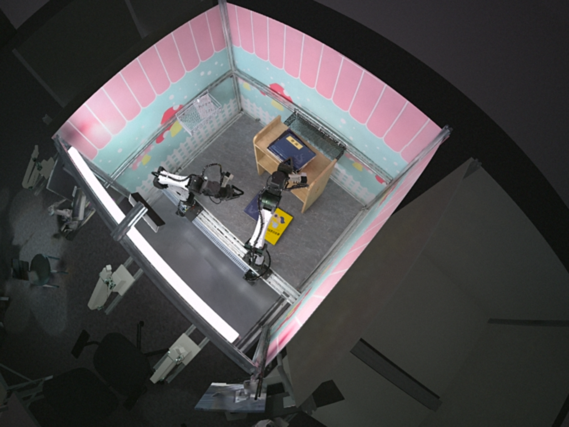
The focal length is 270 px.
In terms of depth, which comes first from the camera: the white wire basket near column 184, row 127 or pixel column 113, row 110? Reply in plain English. Pixel column 113, row 110.
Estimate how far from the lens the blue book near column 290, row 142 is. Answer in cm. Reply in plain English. Close to 134 cm.
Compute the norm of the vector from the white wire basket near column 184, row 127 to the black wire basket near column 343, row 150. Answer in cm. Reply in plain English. About 95 cm.
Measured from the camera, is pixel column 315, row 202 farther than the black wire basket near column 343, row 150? yep
